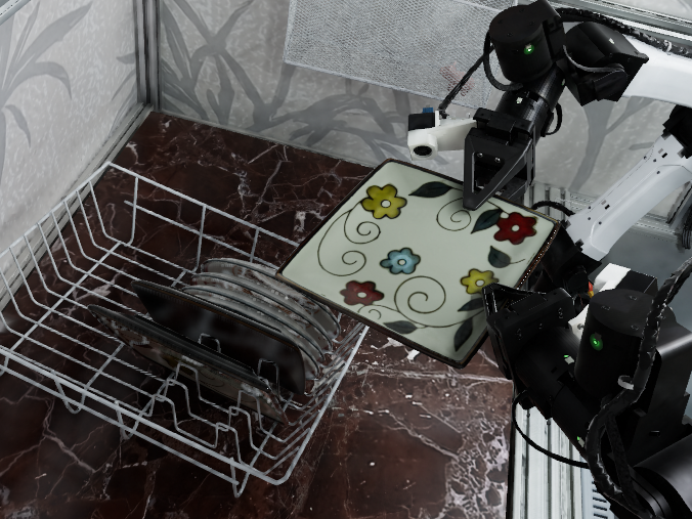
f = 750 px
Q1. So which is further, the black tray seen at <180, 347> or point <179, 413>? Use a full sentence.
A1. Of the black tray seen at <180, 347> and point <179, 413>, the one sitting further away is point <179, 413>.

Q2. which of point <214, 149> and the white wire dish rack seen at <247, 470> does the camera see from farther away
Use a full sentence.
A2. Between point <214, 149> and the white wire dish rack seen at <247, 470>, the object deeper in the scene is point <214, 149>.

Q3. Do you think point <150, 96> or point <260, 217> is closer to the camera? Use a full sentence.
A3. Of point <150, 96> and point <260, 217>, the lower depth value goes to point <260, 217>.

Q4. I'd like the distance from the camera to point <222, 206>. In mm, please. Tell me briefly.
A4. Point <222, 206> lies at roughly 1222 millimetres from the camera.

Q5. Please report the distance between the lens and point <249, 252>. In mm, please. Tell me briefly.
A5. Point <249, 252> sits 1160 millimetres from the camera.

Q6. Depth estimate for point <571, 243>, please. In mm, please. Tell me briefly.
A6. The range from the camera to point <571, 243> is 1048 millimetres.

